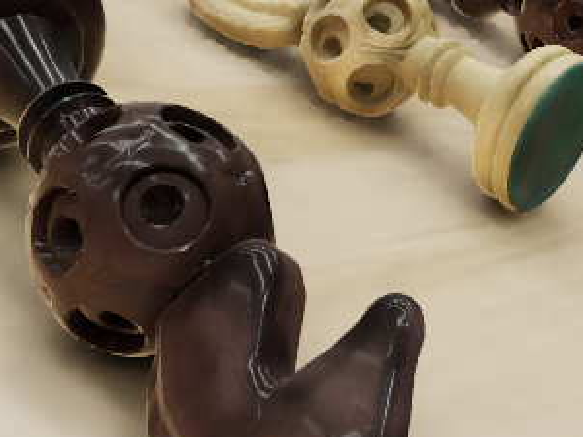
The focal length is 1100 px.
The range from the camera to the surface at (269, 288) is 10.6 cm.
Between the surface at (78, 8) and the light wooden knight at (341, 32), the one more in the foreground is the surface at (78, 8).
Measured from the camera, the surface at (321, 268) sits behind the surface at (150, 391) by 4.6 cm.
